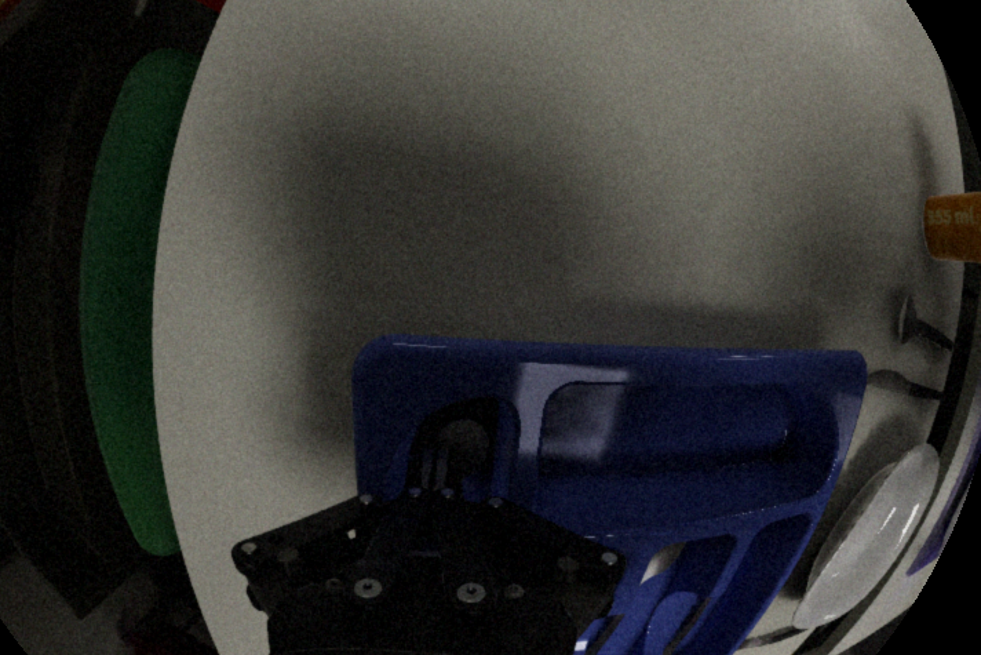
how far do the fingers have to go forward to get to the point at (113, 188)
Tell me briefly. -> Looks like 0.034 m.
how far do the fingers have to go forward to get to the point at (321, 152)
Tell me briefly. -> Looks like 0.021 m.
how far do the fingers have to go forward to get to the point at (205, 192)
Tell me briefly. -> Looks like 0.029 m.
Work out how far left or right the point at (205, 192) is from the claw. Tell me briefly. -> Estimate: 0.143 m left.
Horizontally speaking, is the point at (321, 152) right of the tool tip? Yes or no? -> No
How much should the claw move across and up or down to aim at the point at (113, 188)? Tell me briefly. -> 0.246 m left and 0.165 m up.
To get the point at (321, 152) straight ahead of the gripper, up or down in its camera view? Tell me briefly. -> Up, in the image.
